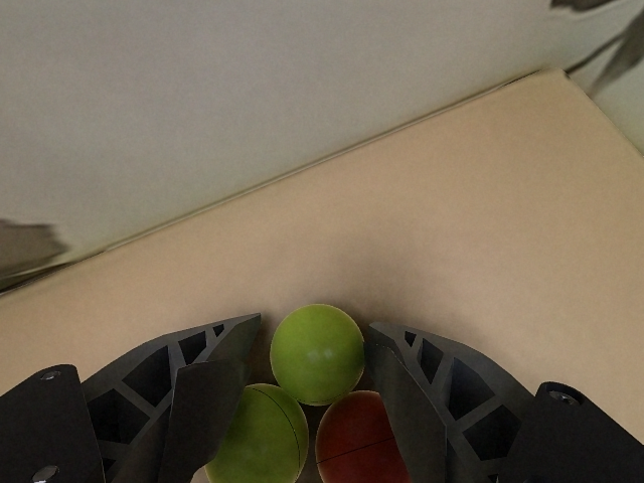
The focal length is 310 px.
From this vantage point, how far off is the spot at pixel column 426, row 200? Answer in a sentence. I'd estimate 6 inches.
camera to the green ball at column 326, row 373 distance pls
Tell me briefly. 4 inches.
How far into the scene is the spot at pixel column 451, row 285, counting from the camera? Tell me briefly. Roughly 5 inches.
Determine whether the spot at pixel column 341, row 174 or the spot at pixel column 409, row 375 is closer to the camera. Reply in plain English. The spot at pixel column 409, row 375, by the look of it.
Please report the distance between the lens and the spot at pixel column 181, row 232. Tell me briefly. Roughly 6 inches.
